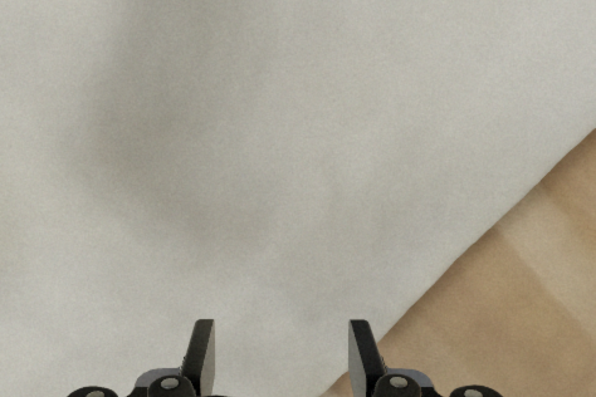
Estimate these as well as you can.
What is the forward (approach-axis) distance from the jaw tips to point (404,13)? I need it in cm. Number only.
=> 3.9
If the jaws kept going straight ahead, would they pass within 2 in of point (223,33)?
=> nope
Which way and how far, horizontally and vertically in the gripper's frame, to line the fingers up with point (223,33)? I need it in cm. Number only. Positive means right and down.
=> [-2.1, -10.4]
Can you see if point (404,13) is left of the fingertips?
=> nope
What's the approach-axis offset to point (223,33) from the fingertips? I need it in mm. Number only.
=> 26
